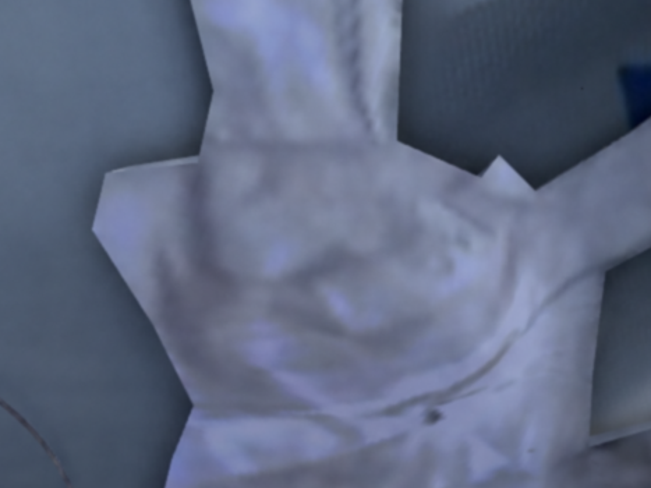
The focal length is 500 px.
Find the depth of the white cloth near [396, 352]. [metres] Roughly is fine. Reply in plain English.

Looking through the camera, the white cloth near [396, 352] is about 0.10 metres away.

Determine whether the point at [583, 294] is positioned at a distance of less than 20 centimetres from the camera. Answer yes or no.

Yes

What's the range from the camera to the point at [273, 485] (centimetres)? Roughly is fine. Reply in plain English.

In camera coordinates, the point at [273, 485] has a depth of 13 centimetres.

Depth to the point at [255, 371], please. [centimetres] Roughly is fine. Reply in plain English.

Relative to the camera, the point at [255, 371] sits at a depth of 11 centimetres.

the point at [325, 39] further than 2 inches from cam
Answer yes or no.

Yes

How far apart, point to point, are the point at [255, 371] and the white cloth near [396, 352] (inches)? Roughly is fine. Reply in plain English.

The distance from the point at [255, 371] to the white cloth near [396, 352] is 1 inch.

